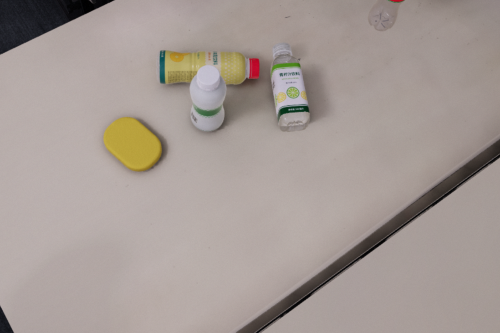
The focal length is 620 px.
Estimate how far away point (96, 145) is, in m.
1.15
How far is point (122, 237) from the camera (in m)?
1.08
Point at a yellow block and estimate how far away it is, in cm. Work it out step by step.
Location: (136, 146)
Opposite edges: (110, 124), (154, 163)
Apparent span = √((154 − 110)² + (163 − 124)²) = 59 px
Physical span ≈ 11.4 cm
Depth = focal length × physical span / apparent span = 620 × 11.4 / 59 = 119.8 cm
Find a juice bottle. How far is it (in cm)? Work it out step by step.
Location: (294, 87)
Opposite edges: (282, 49), (295, 130)
Apparent span = √((295 − 282)² + (130 − 49)²) = 82 px
Physical span ≈ 16.6 cm
Depth = focal length × physical span / apparent span = 620 × 16.6 / 82 = 125.5 cm
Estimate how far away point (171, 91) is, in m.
1.21
